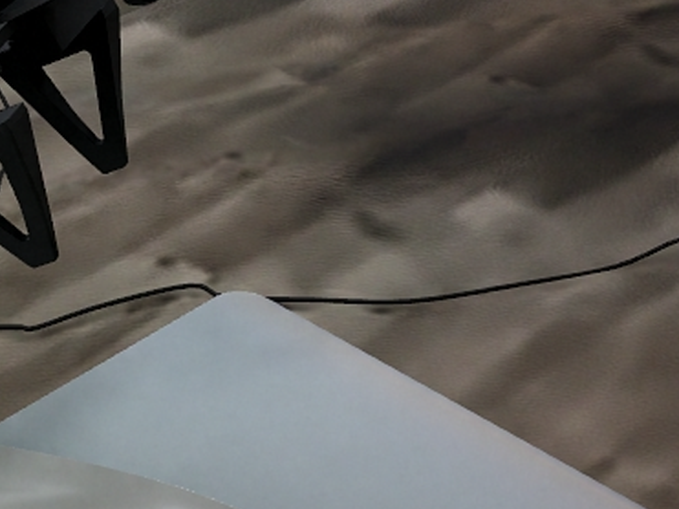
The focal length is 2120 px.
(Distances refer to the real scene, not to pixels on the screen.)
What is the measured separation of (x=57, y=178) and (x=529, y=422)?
685mm

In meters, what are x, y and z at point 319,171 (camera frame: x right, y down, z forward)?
(-0.026, -0.106, 2.693)

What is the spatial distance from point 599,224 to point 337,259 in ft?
1.181

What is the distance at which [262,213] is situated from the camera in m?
2.590

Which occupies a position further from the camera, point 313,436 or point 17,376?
point 17,376

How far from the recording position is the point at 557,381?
7.770 feet

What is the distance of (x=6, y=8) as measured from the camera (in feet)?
2.958

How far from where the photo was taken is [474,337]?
2421 millimetres

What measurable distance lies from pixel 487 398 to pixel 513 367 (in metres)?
0.072

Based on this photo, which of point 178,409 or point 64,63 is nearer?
point 178,409

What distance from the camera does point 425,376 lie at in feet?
7.693

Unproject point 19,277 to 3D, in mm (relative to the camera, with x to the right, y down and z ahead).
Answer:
(-366, 26, 2406)

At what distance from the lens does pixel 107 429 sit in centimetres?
96.4

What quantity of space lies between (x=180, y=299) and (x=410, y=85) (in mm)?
648

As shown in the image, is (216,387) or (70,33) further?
(216,387)

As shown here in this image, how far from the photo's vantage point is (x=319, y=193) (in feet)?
8.685

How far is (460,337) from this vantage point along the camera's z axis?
241.7 centimetres

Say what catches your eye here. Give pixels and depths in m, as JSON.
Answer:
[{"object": "white telephone handset", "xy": [35, 500], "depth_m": 0.865}]
